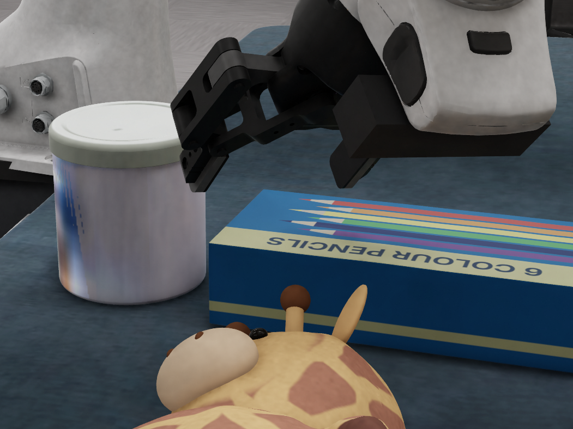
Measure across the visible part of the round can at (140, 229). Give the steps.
True size ≈ 9.0 cm
Edges: (56, 229), (205, 229)
Apparent size = 205 − 56 = 149 px
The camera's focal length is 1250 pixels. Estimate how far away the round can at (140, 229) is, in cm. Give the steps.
Distance = focal length × true size / apparent size = 1250 × 9.0 / 149 = 75.5 cm
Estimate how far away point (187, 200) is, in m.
0.737
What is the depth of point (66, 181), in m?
0.730
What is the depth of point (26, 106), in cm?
96.4
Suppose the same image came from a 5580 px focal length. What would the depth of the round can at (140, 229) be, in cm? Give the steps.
Distance = focal length × true size / apparent size = 5580 × 9.0 / 149 = 337.0 cm
